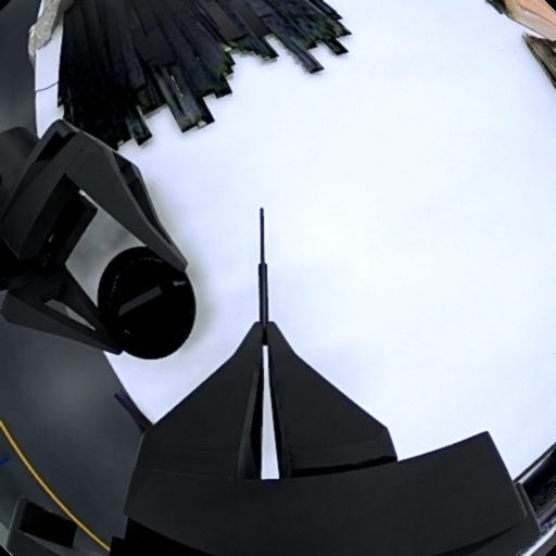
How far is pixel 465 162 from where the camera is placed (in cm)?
17.8

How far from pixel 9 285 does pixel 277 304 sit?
0.75 m

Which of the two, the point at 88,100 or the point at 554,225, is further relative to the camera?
the point at 554,225

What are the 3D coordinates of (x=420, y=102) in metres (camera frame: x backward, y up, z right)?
(-0.174, 0.154, 0.125)

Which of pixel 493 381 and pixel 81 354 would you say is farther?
pixel 81 354

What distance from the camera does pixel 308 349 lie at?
18.1 centimetres

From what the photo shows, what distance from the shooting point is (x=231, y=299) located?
17.8 cm

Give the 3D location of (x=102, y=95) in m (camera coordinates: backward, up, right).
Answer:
(-0.157, 0.160, -0.154)

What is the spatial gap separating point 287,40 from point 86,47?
0.21 m

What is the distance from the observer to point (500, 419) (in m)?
0.19

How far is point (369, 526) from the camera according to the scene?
0.087 ft

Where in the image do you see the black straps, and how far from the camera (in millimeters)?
(149,21), 156 millimeters

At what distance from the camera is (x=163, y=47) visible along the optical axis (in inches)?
6.26

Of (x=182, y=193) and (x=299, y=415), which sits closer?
(x=299, y=415)

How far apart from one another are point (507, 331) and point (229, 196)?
0.28 m

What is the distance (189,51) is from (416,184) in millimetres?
222

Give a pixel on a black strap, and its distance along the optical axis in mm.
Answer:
(231, 32), 158 mm

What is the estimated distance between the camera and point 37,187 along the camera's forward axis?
0.08m

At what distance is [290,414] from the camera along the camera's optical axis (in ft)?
0.16
